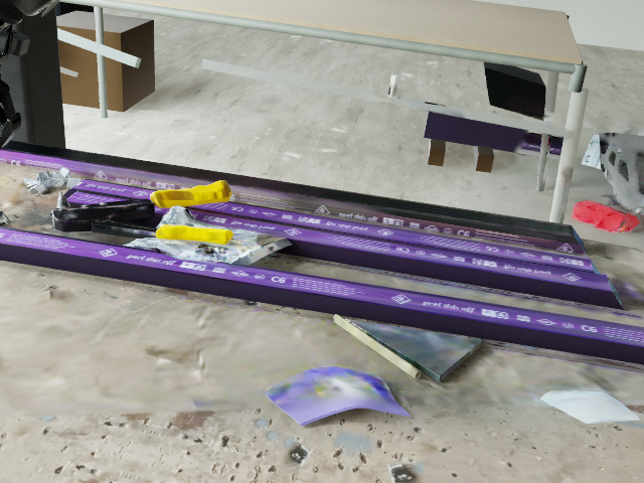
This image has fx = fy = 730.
### Could you estimate how far the black metal profile at (455,216) is from the camera? Give it in m. Answer in JSON.
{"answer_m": 1.24}

### What depth does the camera see the purple metal profiles at (354,228) at? Give it in m. Answer in JSON.
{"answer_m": 1.16}

### Please compute the straight-line distance between the purple metal profiles at (354,228) and the black metal profile at (455,216). Give it in m. Answer in JSON.
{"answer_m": 0.19}

### What's nearer the camera in this picture, the spot at (365,294) or the spot at (502,31)? Answer in JSON.
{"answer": "spot at (365,294)"}

### Give me the range from the camera to the spot at (316,31). Give it in m. Answer in JSON.
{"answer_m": 2.38}

### The spot at (50,264): more than 2 m from the lens or not? Answer in JSON.
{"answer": false}

### Does the spot at (24,161) or the spot at (340,12) sit farther from the camera? Answer in JSON.
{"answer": "spot at (340,12)"}

### Say the depth of the spot at (330,254). Give it in m. Answer in JSON.
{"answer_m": 1.11}

